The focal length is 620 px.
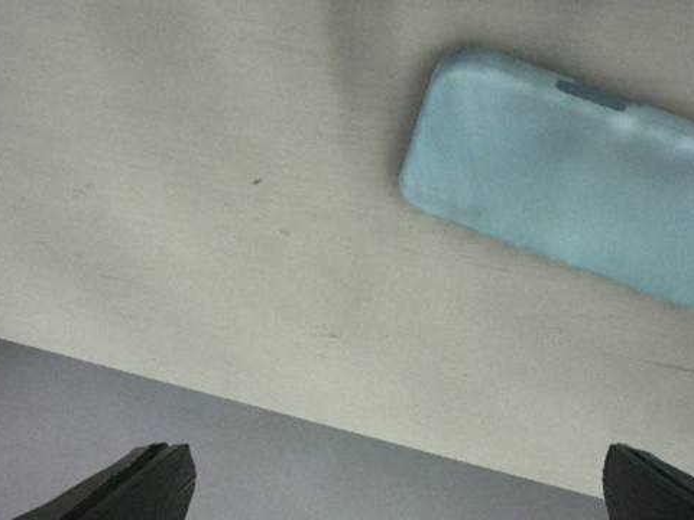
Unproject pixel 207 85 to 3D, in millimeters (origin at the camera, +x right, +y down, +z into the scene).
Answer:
(-56, -70, 254)

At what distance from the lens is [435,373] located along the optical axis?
38.8 centimetres

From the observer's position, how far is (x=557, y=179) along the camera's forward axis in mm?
214

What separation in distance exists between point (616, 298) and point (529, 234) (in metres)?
0.065

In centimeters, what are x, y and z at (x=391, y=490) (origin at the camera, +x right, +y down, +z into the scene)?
(3.9, 20.4, 55.2)

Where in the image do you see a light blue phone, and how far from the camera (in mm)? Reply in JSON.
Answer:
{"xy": [607, 165], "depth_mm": 202}

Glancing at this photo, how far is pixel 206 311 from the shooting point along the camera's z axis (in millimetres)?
424

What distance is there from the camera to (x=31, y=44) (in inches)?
10.62

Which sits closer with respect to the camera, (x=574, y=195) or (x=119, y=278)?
(x=574, y=195)

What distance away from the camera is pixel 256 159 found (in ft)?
0.921

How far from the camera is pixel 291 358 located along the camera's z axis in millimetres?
442

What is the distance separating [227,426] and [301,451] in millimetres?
78

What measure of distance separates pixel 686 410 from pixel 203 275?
28.5 centimetres

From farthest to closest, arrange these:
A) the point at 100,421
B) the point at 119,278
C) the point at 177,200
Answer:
the point at 100,421
the point at 119,278
the point at 177,200

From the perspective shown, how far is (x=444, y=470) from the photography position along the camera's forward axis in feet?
1.826

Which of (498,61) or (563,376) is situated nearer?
(498,61)

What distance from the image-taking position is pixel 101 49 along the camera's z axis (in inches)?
10.17

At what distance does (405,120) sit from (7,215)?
29.4 cm
